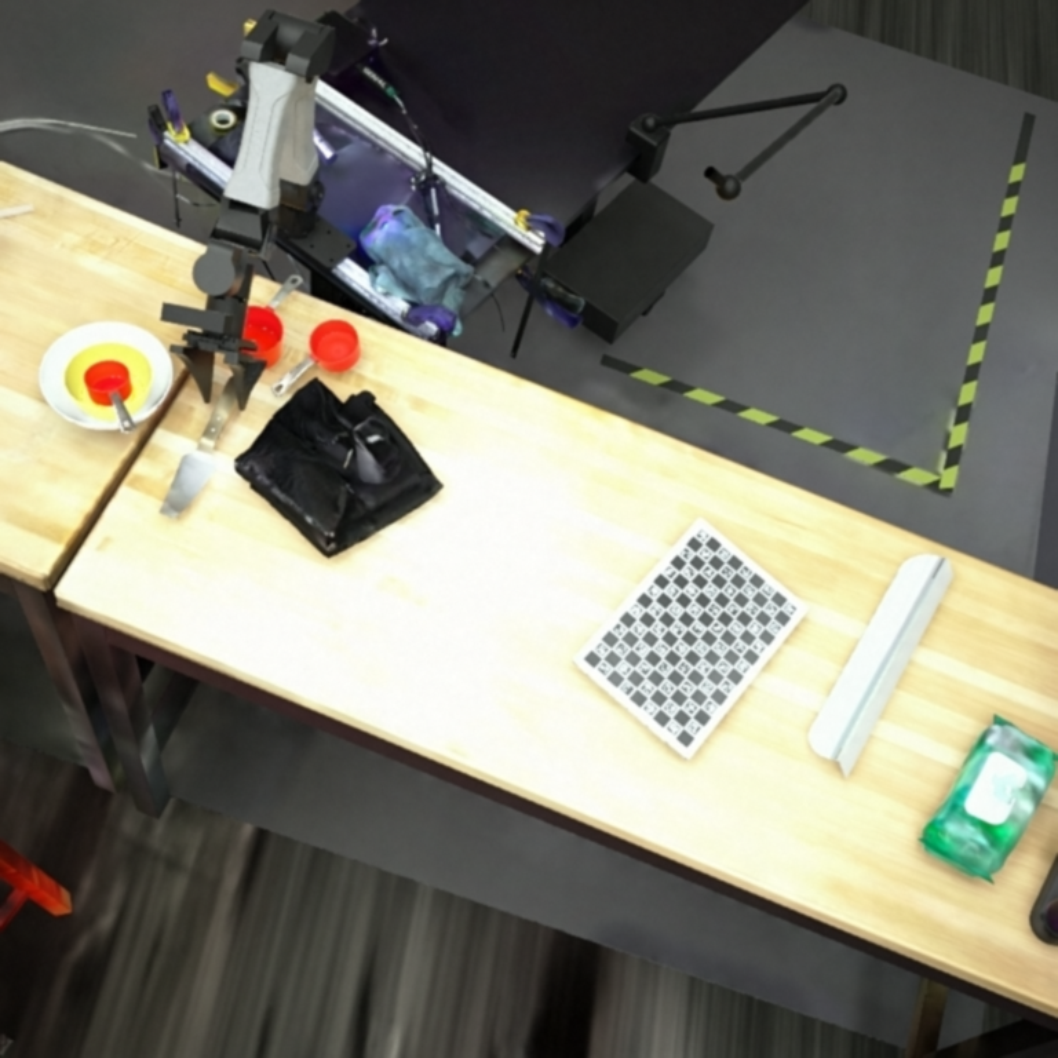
Operator: What's the camera's distance to the blue-grey cloth located at (441, 280)? (in m) Digits only.
Robot: 2.09
Operator: Judging by the image, how wide do you think the checkered calibration board located at (653, 668) is? (in m) Digits only.
Robot: 0.20
Operator: Would a 0.1 metres slot accommodate the long white strip located at (890, 648) widthwise?
Robot: yes
Operator: Range to the checkered calibration board located at (653, 668)? (in m) Digits only.
Robot: 1.82
